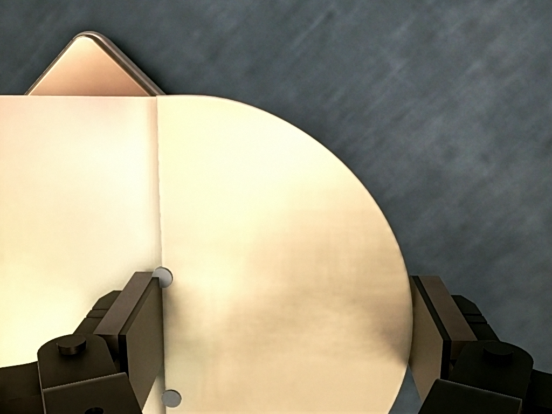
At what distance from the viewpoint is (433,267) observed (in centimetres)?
21.1

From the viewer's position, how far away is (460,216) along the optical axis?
0.675 ft

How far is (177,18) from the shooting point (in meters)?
0.19

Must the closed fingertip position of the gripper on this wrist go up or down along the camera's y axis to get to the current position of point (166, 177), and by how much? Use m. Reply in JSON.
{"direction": "up", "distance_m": 0.033}

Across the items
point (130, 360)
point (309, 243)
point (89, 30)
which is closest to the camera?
point (130, 360)

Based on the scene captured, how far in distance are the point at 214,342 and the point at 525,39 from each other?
0.13m

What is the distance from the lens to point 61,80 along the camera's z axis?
0.18 metres

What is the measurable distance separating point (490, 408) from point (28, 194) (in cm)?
11.8

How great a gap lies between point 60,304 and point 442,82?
0.428 ft

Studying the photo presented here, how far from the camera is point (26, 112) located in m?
0.15

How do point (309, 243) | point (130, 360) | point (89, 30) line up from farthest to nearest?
point (89, 30) → point (309, 243) → point (130, 360)

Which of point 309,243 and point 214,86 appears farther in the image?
point 214,86

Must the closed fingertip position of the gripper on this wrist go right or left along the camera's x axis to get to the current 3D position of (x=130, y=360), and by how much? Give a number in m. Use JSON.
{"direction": "left", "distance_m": 0.031}

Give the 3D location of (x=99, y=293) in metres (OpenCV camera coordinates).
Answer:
(-0.045, 0.022, 0.159)

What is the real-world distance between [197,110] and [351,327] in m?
0.06

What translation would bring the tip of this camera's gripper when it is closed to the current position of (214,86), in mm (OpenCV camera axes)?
(-22, -65, 42)

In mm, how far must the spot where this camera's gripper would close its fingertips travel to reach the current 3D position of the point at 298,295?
10

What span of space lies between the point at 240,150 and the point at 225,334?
0.05m

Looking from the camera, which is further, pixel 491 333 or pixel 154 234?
pixel 154 234

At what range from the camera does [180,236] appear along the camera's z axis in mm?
146

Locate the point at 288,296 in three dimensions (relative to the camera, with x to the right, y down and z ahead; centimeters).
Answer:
(0.3, 2.1, 14.8)

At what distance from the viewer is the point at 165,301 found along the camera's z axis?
151 mm

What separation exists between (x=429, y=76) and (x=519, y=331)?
0.09 m

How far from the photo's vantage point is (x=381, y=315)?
147 millimetres

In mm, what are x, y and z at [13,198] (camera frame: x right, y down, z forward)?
(-66, -2, 155)

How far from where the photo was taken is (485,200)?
204 millimetres

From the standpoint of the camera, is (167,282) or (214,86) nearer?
(167,282)
